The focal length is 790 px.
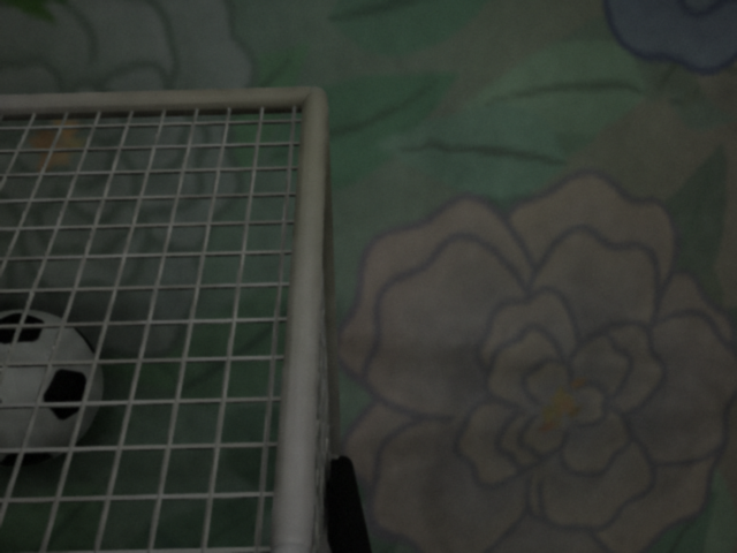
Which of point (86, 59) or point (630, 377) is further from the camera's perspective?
point (630, 377)

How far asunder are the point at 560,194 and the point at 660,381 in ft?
0.21

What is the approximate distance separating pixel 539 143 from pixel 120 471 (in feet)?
0.46

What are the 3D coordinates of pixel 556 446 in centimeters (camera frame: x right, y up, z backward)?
(5.4, -4.9, -22.9)

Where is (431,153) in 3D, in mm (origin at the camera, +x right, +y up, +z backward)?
(16, 32, -207)

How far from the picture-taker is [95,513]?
0.678ft

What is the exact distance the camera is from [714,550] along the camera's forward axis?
0.25 m

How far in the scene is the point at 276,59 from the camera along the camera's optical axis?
195mm

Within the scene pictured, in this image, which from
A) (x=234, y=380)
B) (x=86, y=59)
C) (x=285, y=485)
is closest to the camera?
(x=285, y=485)

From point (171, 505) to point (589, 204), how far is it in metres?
0.14

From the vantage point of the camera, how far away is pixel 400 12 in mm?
198

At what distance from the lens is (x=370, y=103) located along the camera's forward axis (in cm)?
20.1

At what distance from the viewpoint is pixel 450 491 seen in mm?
226

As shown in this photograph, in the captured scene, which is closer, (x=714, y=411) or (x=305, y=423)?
(x=305, y=423)

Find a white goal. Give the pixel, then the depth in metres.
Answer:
[309,315], 0.087 metres

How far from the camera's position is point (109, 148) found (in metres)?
0.11

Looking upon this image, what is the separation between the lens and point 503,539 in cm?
23.4

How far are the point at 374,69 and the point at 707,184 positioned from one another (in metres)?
0.10
